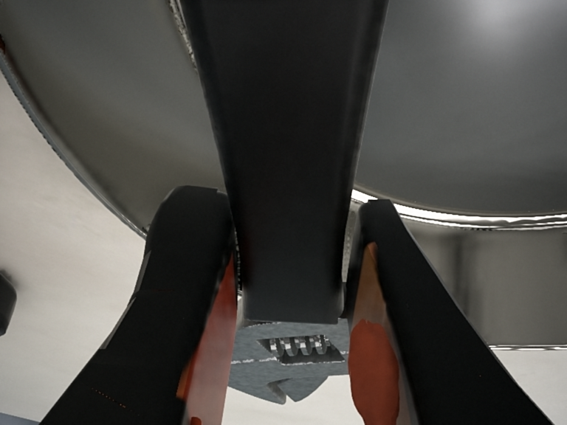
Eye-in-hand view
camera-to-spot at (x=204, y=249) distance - 7.5 cm
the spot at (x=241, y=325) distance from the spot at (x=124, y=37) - 6.4 cm
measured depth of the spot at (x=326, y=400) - 38.7 cm
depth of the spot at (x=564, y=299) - 17.7 cm
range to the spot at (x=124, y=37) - 10.7 cm
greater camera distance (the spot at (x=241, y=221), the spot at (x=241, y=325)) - the spot at (x=241, y=325)
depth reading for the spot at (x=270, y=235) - 7.9 cm
